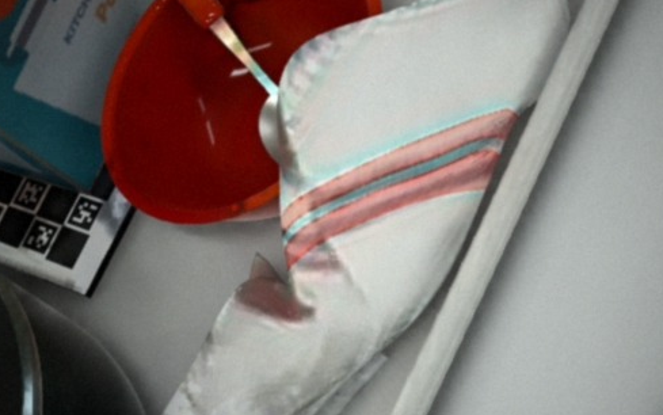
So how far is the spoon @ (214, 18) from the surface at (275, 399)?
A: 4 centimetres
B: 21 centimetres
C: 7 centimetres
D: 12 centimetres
B: 21 centimetres
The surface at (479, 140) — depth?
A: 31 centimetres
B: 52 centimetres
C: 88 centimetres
C: 88 centimetres
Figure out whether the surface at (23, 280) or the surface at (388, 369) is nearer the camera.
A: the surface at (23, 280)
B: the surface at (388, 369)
B: the surface at (388, 369)
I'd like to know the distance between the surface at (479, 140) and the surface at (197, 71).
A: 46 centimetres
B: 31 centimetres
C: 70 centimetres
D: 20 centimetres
D: 20 centimetres
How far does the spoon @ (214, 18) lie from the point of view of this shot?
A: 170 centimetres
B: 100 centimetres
B: 100 centimetres
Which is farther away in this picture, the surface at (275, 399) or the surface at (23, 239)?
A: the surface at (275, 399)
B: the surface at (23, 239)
B: the surface at (23, 239)
